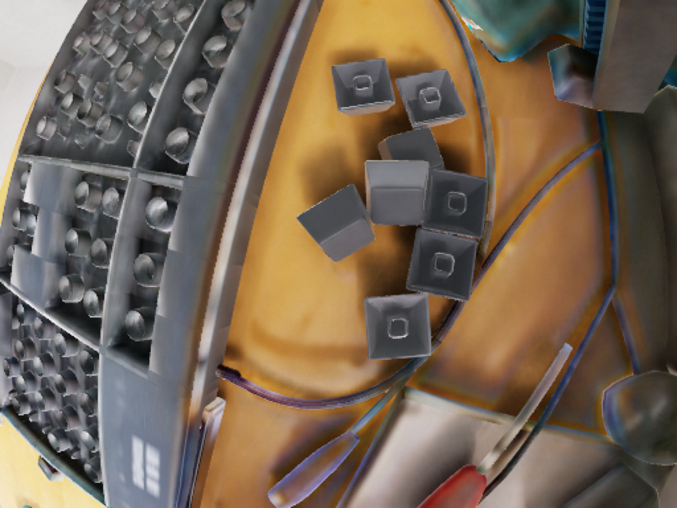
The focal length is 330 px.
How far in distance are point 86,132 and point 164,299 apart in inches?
3.66

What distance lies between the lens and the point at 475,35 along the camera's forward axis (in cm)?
10.0

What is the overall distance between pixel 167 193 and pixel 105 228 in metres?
0.033

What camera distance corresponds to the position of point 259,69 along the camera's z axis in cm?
9.0

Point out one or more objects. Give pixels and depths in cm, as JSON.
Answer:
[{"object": "keycap", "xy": [385, 338], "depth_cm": 9.9}, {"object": "cable", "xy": [472, 72], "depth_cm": 9.8}, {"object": "red screwdriver", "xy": [446, 496], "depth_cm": 7.2}]

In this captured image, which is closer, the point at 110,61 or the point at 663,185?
the point at 663,185

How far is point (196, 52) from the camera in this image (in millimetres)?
101

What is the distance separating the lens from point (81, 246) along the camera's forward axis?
0.335ft

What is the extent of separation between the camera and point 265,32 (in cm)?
9.1

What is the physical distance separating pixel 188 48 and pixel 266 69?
0.038 m

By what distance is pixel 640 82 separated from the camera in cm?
4.9

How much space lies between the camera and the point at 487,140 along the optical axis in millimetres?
96

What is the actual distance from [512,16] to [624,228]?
89mm

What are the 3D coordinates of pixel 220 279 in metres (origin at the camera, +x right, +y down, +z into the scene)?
(-0.033, 0.007, 0.090)

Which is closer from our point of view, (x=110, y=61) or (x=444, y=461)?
(x=444, y=461)

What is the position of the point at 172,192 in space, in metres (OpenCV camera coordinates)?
(-0.056, -0.021, 0.102)

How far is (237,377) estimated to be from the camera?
0.323 ft
